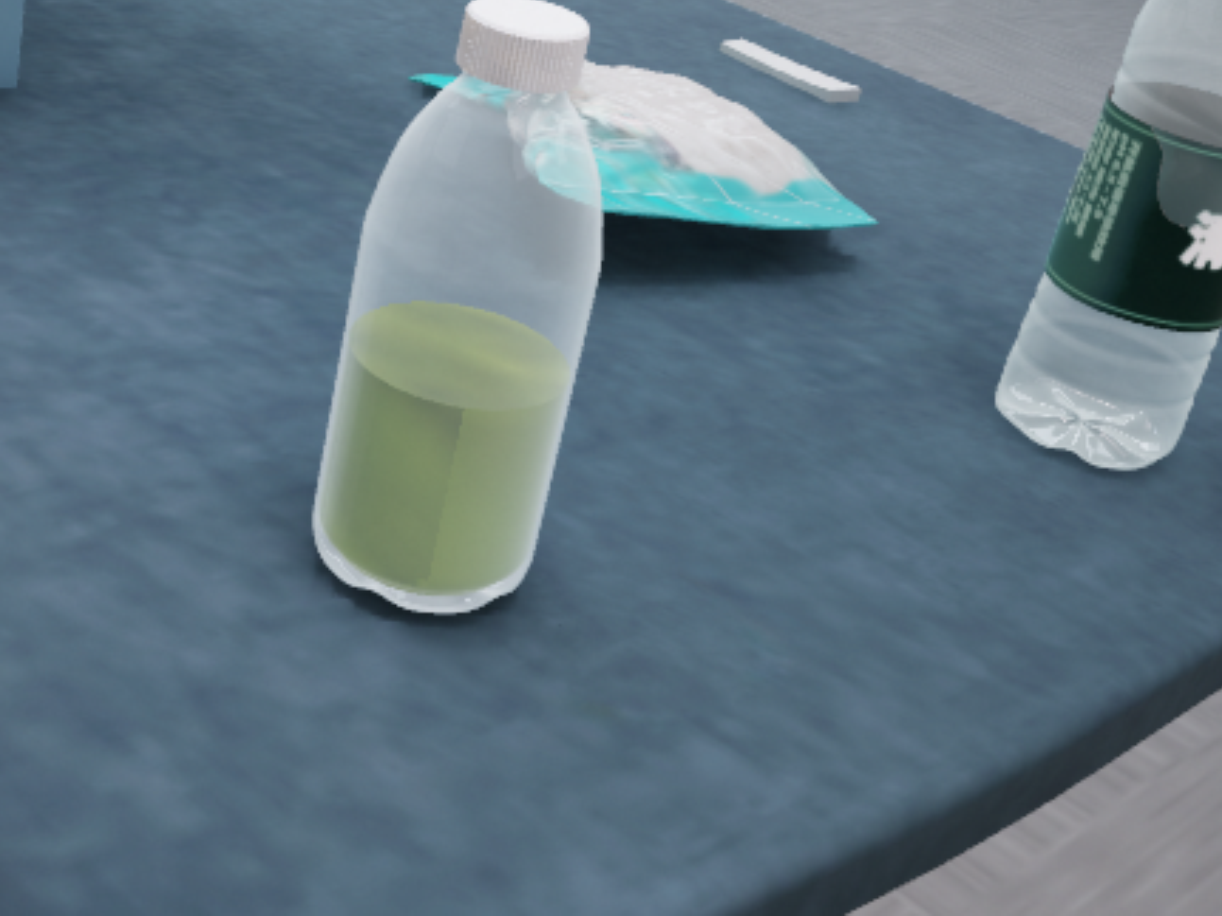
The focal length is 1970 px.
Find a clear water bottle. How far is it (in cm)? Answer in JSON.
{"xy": [1175, 143], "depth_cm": 60.4}
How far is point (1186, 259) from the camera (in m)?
0.615
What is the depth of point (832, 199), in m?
0.783
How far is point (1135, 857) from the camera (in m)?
1.667
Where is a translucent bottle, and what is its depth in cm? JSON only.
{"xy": [429, 361], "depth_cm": 48.4}
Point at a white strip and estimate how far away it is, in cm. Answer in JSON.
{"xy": [764, 58], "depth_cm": 99.9}
